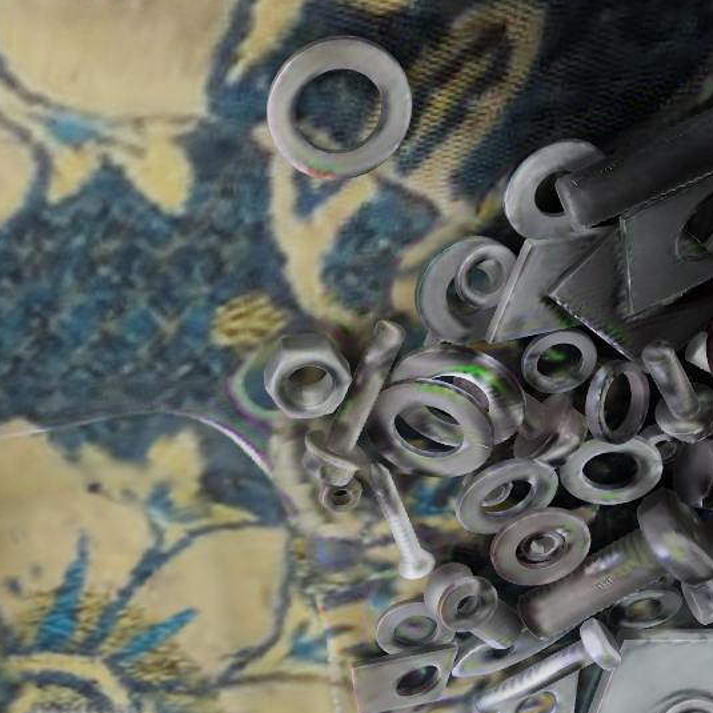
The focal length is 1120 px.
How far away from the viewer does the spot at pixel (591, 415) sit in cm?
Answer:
Roughly 21.9 centimetres.
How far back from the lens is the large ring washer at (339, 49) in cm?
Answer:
Roughly 18.4 centimetres.
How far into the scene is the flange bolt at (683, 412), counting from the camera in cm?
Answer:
Roughly 22.4 centimetres.
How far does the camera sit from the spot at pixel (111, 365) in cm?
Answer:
Roughly 21.3 centimetres.
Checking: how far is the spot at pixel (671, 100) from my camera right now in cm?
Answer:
Roughly 19.9 centimetres.
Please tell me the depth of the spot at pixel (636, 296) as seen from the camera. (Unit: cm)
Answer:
Roughly 20.8 centimetres.
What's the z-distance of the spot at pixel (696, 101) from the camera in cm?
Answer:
Roughly 20.0 centimetres.
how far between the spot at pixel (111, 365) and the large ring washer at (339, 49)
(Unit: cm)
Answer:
Roughly 7.3 centimetres.
